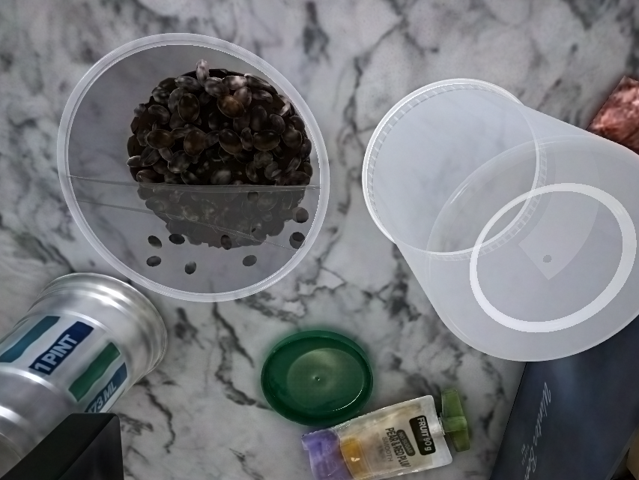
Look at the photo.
[request] Give your best guess for how wide the green lid seen at (332, 395) is. Round it. Tell me briefly.
[reply] Close to 3 inches.
[request] I'm trying to figure out if the clear cup seen at (574, 212) or the small packet seen at (399, 424) is closer to the camera. Which? Tell me briefly.
[reply] The clear cup is the nearer one.
[request] How much distance separates the camera from the plastic cup seen at (210, 214)? Round it. Tell me briefly.
[reply] It's 6 inches away.
[request] I need the actual distance from the green lid seen at (332, 395) to the small packet seen at (399, 424), not the on-screen one. Round it. Tell me briefly.
[reply] Somewhere around 2 inches.
[request] Give me the direct distance from the clear cup seen at (574, 212) to the plastic cup seen at (210, 214). Round it. Tell me briefly.
[reply] Around 5 inches.
